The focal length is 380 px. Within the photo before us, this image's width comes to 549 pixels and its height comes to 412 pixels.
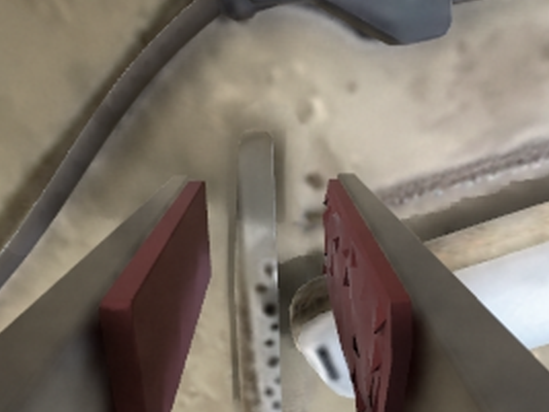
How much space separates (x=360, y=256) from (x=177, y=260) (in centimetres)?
2.5

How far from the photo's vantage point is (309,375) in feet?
0.38

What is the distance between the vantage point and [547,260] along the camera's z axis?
0.08 meters

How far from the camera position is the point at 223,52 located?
85mm

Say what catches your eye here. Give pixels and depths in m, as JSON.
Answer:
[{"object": "tweezers", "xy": [260, 373], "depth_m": 0.111}]

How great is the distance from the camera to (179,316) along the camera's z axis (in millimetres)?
54

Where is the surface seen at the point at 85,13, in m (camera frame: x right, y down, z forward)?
(-0.042, -0.042, 0.082)

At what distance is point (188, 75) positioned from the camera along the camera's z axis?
0.09 metres

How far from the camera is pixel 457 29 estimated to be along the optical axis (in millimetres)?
84

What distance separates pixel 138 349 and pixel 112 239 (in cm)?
1.5

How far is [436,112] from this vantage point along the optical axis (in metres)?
0.09

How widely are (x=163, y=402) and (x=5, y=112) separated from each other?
80 millimetres

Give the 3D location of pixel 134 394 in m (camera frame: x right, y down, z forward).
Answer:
(-0.014, 0.019, 0.039)

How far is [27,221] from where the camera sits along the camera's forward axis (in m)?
0.08
